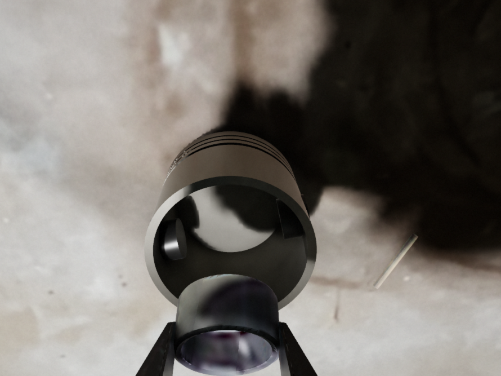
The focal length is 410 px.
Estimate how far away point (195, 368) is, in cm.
11.9
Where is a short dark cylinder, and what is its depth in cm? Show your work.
Location: (214, 315)
Opposite edges: (175, 324), (278, 324)
Span in the image = 278 − 175 = 103 px
Physical span ≈ 2.7 cm
Depth = focal length × physical span / span in the image = 410 × 2.7 / 103 = 10.7 cm
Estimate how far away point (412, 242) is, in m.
0.201
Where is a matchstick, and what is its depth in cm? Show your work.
Location: (409, 242)
Opposite edges: (375, 287), (415, 234)
Span in the image = √((415 − 375)² + (287 − 234)²) = 66 px
Physical span ≈ 3.4 cm
Depth = focal length × physical span / span in the image = 410 × 3.4 / 66 = 21.1 cm
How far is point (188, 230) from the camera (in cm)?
18.5
